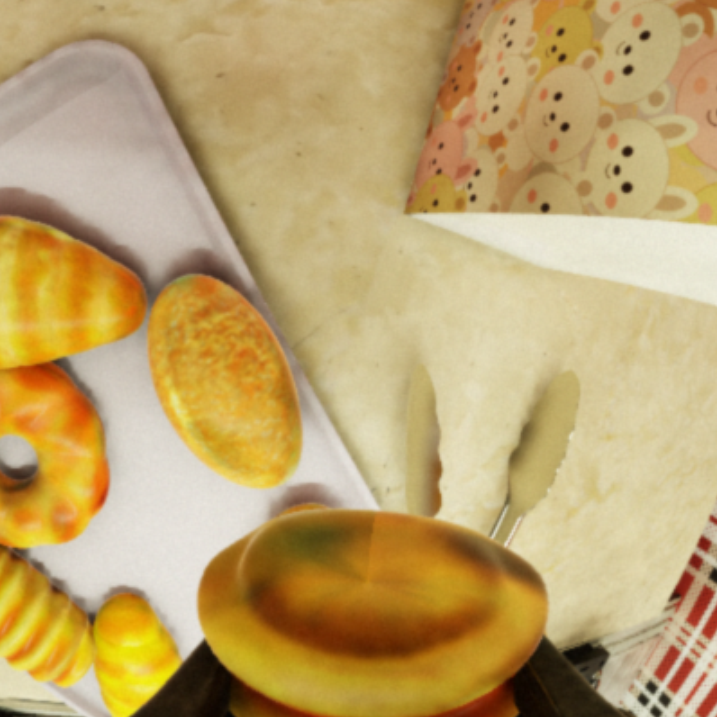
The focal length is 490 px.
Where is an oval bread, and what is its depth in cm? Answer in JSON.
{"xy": [245, 406], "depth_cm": 20.5}
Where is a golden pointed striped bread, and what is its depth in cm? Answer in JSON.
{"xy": [8, 294], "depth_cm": 15.5}
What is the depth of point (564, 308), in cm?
32.0
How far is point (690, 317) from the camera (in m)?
0.384
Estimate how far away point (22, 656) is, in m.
0.204
